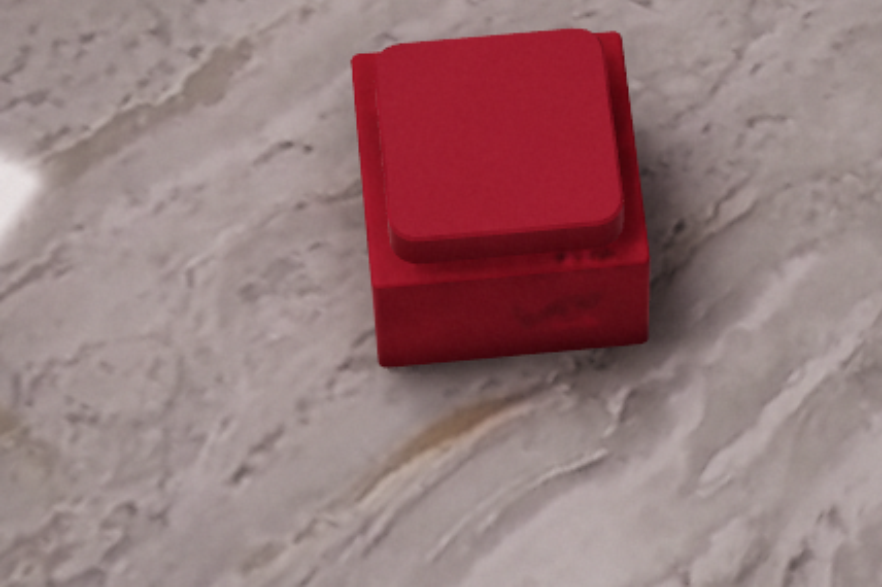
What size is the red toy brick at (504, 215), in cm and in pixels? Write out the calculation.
Actual size ≈ 3.8 cm
Edges: (488, 35), (518, 356)
Size in pixels = √((518 − 488)² + (356 − 35)²) = 322 px
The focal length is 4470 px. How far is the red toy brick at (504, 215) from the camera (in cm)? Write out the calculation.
Depth = focal length × actual size ÷ size in pixels = 4470 × 3.8 ÷ 322 = 52.8 cm
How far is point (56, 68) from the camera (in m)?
0.541
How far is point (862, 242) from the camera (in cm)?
53.0
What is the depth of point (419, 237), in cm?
50.0
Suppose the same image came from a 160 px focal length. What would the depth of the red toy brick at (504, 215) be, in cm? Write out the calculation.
Depth = focal length × actual size ÷ size in pixels = 160 × 3.8 ÷ 322 = 1.9 cm
